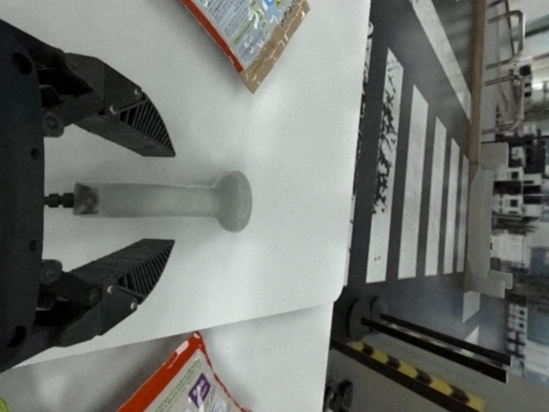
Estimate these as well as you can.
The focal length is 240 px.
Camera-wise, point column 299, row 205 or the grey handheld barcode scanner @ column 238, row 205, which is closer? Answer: the grey handheld barcode scanner @ column 238, row 205
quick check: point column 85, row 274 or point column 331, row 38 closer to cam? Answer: point column 85, row 274
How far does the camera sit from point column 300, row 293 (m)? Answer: 0.411 m
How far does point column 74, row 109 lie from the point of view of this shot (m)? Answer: 0.088 m
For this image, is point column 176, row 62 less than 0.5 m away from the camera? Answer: yes
